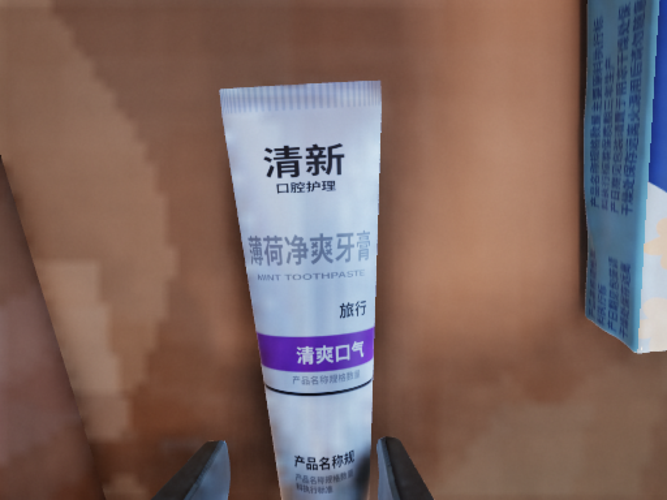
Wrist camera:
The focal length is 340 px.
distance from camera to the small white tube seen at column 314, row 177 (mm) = 73
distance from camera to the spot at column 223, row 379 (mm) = 93
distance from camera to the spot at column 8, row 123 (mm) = 74
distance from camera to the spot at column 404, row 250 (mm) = 83
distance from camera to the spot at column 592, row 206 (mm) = 76
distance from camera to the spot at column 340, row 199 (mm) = 74
